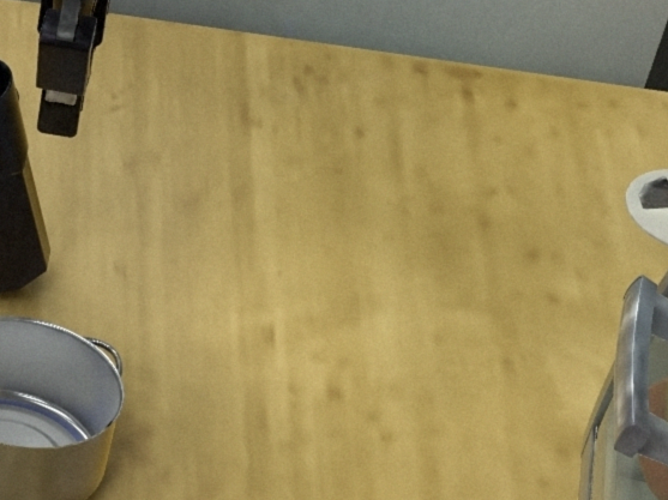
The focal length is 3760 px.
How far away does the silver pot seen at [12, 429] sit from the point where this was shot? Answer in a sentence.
The z-distance from the camera to the silver pot seen at [12, 429] is 216 centimeters.

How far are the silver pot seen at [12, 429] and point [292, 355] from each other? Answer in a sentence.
Between the silver pot seen at [12, 429] and point [292, 355], the distance is 20 centimeters.

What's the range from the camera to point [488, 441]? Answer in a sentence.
From the viewpoint of this photo, point [488, 441] is 224 centimeters away.

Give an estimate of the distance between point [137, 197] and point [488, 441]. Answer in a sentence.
Going straight from point [137, 197] to point [488, 441] covers 29 centimeters.

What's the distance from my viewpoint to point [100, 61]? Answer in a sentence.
Seen from the camera, point [100, 61] lies at a depth of 248 centimeters.

